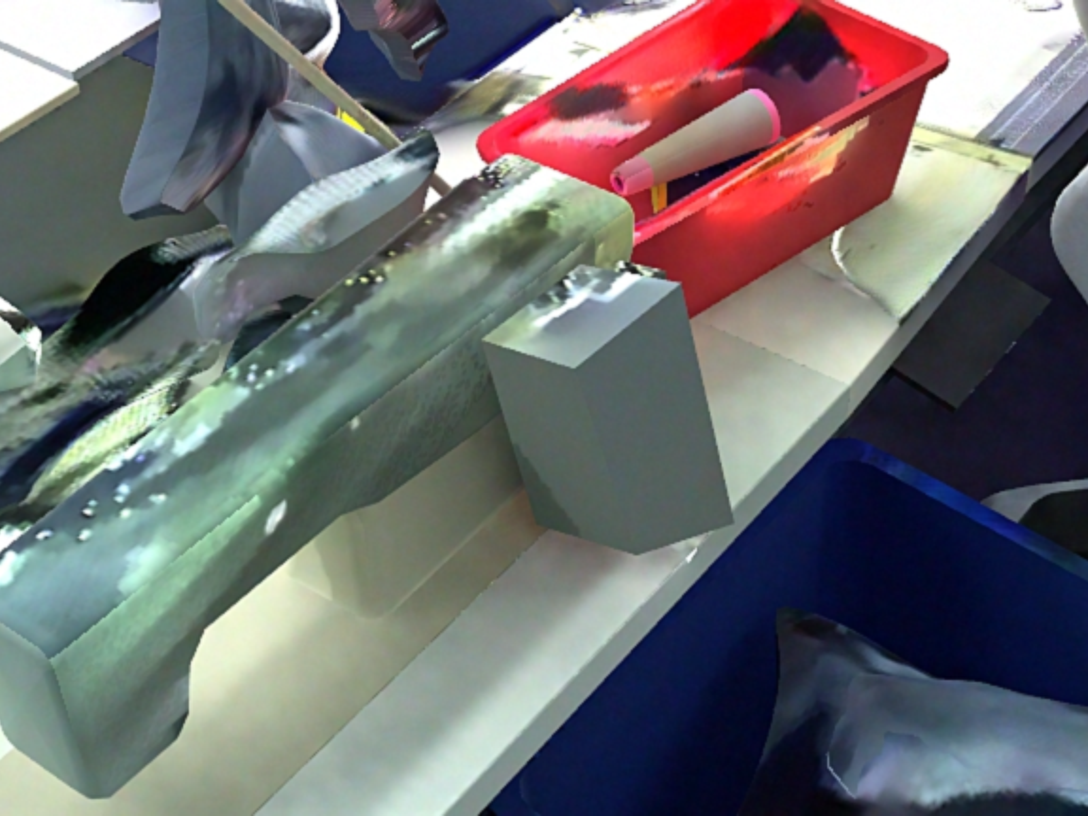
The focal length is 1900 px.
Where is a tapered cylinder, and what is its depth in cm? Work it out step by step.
Pixel: (718, 127)
Edges: (615, 188), (775, 108)
Apparent span = √((775 − 615)² + (188 − 108)²) = 179 px
Actual span ≈ 16.8 cm
Depth = focal length × actual span / apparent span = 1900 × 16.8 / 179 = 178.3 cm
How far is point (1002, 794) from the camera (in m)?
1.432
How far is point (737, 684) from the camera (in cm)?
170.4
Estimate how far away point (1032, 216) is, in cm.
281.0
